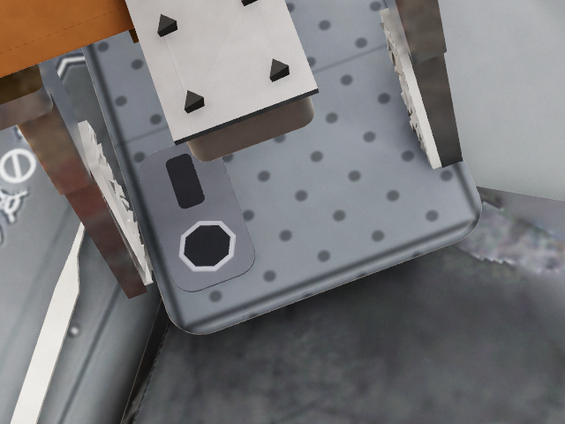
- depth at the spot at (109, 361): 19.5 in
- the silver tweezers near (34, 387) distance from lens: 19.3 in
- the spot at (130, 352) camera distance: 19.5 in
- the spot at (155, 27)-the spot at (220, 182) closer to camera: the spot at (155, 27)
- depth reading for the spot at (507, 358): 18.5 in
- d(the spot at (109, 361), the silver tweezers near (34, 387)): 0.7 in
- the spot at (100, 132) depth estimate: 20.6 in
